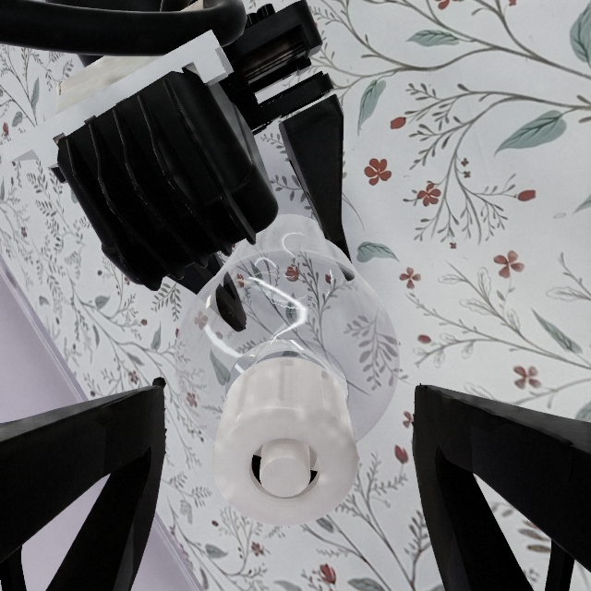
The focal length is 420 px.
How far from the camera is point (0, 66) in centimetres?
50.8

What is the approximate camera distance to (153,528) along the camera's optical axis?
48.1 cm

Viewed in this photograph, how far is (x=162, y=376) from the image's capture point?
418 millimetres

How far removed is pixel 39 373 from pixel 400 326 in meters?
0.49

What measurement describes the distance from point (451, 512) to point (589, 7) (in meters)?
0.23

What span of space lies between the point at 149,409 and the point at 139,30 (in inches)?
2.68

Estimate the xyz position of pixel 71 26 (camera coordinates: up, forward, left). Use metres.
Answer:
(0.045, 0.070, 0.037)

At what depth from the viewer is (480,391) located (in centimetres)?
24.4

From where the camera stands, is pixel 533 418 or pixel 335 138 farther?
pixel 335 138

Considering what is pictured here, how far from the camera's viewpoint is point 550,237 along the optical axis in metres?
0.21

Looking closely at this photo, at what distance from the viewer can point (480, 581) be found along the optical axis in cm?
6.3

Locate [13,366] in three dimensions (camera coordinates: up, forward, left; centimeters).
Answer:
(-8.9, 52.9, 35.5)

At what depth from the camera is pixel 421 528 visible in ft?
0.92

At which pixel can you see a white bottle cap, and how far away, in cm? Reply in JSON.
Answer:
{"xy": [271, 454], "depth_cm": 7.5}

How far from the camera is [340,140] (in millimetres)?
147

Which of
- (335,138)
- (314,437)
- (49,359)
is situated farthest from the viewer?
(49,359)

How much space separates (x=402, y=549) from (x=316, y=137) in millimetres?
281

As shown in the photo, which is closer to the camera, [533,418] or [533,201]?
[533,418]
